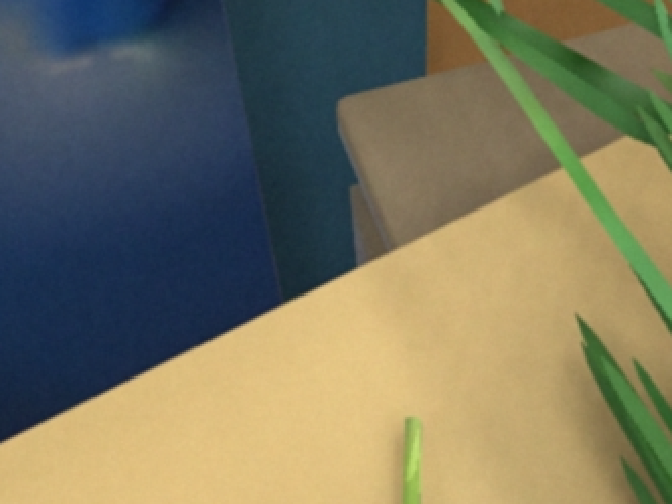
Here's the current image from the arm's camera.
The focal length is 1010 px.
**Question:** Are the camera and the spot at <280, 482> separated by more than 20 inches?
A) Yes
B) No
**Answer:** B

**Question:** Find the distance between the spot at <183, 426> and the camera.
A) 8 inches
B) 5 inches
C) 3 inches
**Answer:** A

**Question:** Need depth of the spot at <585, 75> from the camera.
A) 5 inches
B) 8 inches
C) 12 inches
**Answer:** B

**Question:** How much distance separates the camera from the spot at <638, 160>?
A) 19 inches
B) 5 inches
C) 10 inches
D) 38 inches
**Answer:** C

